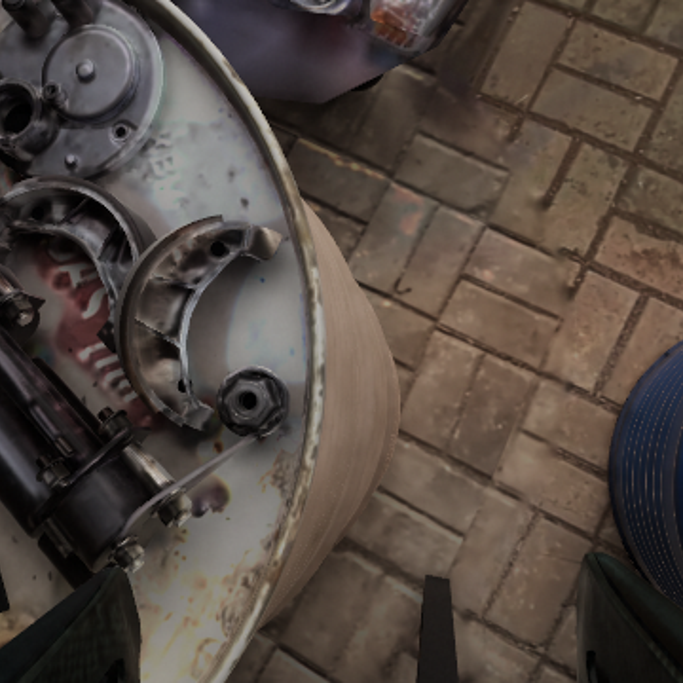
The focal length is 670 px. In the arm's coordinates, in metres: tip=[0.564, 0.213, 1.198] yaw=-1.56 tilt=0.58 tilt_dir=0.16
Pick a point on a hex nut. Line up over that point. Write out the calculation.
Hex nut: at (264, 403)
Where the gripper would land: (430, 436)
Error right in the picture ≈ -0.069 m
Error up in the picture ≈ 0.038 m
Picture right, in the arm's axes = (cos(yaw), sin(yaw)) = (cos(-1.56), sin(-1.56)) = (0.011, -1.000)
Picture up, in the arm's axes = (-sin(yaw), cos(yaw)) = (1.000, 0.011)
Move = error right × picture right + error up × picture up = -0.069 × (0.011, -1.000) + 0.038 × (1.000, 0.011) = (0.037, 0.069) m
New position = tip + move = (0.564, 0.213) + (0.037, 0.069) = (0.601, 0.282) m
Length of the move = √(0.037² + 0.069²) = 0.078 m
Lined up before the move (within 0.02 m)? 0.078 ≥ 0.02, so no
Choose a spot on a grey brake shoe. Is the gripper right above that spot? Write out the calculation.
Grey brake shoe: at (54, 202)
Where the gripper would land: (430, 436)
Error right in the picture ≈ -0.191 m
Error up in the picture ≈ 0.157 m
Picture right, in the arm's axes = (cos(yaw), sin(yaw)) = (cos(-1.56), sin(-1.56)) = (0.011, -1.000)
Picture up, in the arm's axes = (-sin(yaw), cos(yaw)) = (1.000, 0.011)
Move = error right × picture right + error up × picture up = -0.191 × (0.011, -1.000) + 0.157 × (1.000, 0.011) = (0.155, 0.193) m
New position = tip + move = (0.564, 0.213) + (0.155, 0.193) = (0.719, 0.406) m
Length of the move = √(0.155² + 0.193²) = 0.248 m
Lined up (within 0.02 m)? 0.248 ≥ 0.02, so no
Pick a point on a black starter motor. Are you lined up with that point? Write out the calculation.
Black starter motor: at (10, 444)
Where the gripper would land: (430, 436)
Error right in the picture ≈ -0.198 m
Error up in the picture ≈ 0.023 m
Picture right, in the arm's axes = (cos(yaw), sin(yaw)) = (cos(-1.56), sin(-1.56)) = (0.011, -1.000)
Picture up, in the arm's axes = (-sin(yaw), cos(yaw)) = (1.000, 0.011)
Move = error right × picture right + error up × picture up = -0.198 × (0.011, -1.000) + 0.023 × (1.000, 0.011) = (0.021, 0.198) m
New position = tip + move = (0.564, 0.213) + (0.021, 0.198) = (0.585, 0.411) m
Length of the move = √(0.021² + 0.198²) = 0.199 m
Lined up (within 0.02 m)? 0.199 ≥ 0.02, so no
